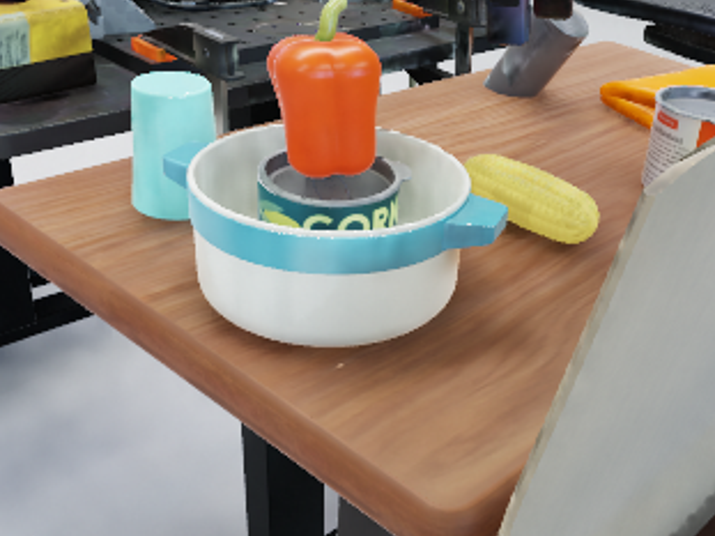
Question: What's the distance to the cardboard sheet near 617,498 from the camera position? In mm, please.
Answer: roughly 345 millimetres

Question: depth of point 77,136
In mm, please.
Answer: roughly 653 millimetres

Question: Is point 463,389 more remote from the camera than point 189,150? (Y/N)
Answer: N

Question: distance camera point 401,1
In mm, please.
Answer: roughly 887 millimetres

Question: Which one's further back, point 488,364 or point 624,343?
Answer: point 488,364

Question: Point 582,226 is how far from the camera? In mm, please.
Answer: roughly 492 millimetres

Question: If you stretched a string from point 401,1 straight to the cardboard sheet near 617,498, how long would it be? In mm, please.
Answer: roughly 639 millimetres

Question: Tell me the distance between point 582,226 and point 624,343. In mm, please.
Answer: roughly 265 millimetres

